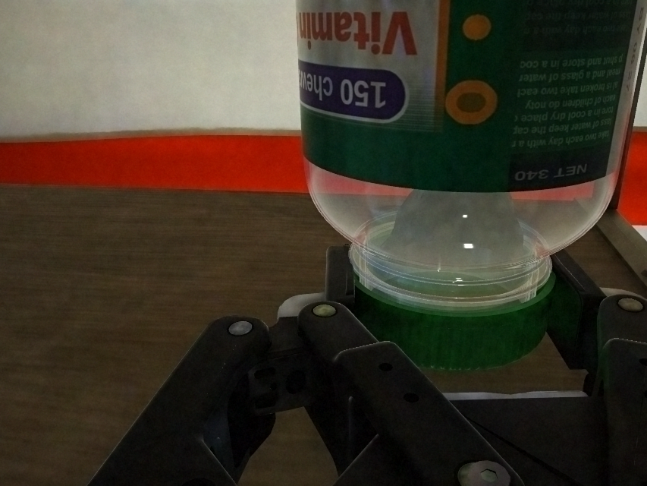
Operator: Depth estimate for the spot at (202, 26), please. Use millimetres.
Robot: 763 millimetres
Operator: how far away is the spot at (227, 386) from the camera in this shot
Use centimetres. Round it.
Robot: 10 centimetres
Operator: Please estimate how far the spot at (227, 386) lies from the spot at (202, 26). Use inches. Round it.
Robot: 30 inches
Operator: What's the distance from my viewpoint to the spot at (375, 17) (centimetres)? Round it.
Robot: 10 centimetres
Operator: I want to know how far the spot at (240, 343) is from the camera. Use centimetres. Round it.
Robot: 11 centimetres
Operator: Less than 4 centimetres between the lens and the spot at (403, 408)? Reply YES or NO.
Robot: NO
